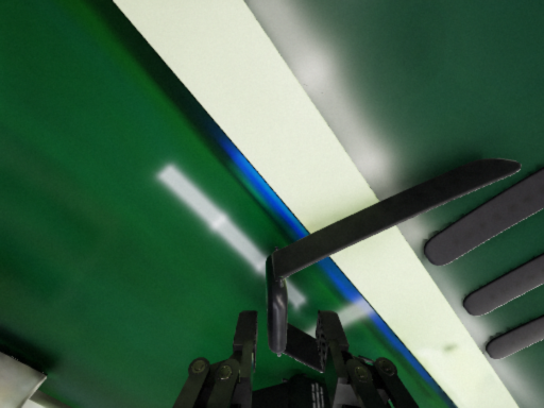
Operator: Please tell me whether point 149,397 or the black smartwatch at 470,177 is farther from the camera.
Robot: point 149,397
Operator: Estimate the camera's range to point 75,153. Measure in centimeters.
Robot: 11.2 centimeters
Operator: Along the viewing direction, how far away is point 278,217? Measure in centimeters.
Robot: 12.5 centimeters
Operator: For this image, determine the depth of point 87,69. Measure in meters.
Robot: 0.099 meters
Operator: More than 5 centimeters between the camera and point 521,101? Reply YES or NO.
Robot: YES
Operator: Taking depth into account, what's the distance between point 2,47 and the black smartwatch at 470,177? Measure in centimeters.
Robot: 21.3 centimeters
